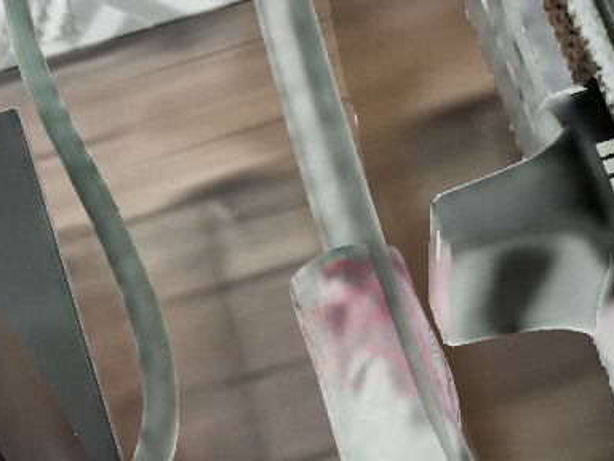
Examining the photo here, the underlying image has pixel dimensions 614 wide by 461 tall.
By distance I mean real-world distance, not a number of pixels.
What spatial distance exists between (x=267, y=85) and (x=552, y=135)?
0.975 m

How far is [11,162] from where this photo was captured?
49.30 inches

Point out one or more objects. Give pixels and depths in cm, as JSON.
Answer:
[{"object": "pinkish-white sleeve", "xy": [371, 365], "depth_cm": 45.7}]

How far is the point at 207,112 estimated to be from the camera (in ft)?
4.486

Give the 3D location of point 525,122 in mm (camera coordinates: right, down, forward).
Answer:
(50, -25, 522)

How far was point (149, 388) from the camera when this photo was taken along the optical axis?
47.0 cm

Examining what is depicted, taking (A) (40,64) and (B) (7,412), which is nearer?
(A) (40,64)

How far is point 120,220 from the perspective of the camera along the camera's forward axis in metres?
0.539

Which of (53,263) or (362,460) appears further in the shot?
(53,263)

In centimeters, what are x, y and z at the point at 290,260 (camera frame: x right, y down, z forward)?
(-1.0, 1.7, 132.3)

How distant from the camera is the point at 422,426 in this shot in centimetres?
45.3

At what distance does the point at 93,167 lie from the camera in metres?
0.564

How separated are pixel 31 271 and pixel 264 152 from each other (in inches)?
7.47

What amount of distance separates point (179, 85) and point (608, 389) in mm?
858

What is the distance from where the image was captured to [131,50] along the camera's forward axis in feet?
4.560

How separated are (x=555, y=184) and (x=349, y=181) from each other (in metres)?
0.101

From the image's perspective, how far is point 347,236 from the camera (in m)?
0.472

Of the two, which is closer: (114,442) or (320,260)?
(320,260)
